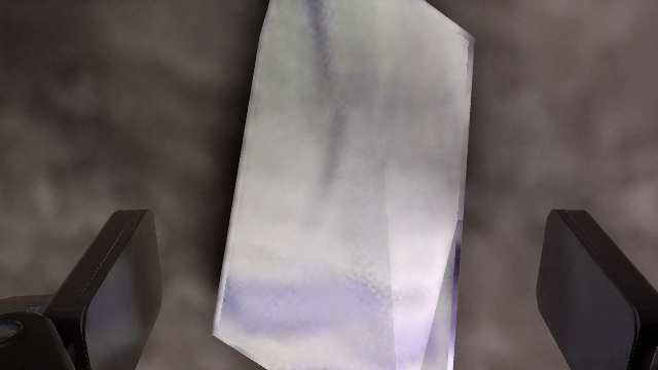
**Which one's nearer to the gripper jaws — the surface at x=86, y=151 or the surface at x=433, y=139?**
the surface at x=433, y=139

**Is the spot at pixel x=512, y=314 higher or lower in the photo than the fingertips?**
lower

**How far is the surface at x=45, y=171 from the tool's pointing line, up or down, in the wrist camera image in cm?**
up by 0.6 centimeters

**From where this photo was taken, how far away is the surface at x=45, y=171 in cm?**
14.8 centimeters

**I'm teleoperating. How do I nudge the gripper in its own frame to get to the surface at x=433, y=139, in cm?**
right by 1.7 centimeters, up by 1.9 centimeters and forward by 0.5 centimeters

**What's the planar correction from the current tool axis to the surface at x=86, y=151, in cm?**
left by 5.9 centimeters and up by 1.1 centimeters

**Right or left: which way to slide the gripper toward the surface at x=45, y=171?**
left

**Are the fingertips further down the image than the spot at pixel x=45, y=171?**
yes

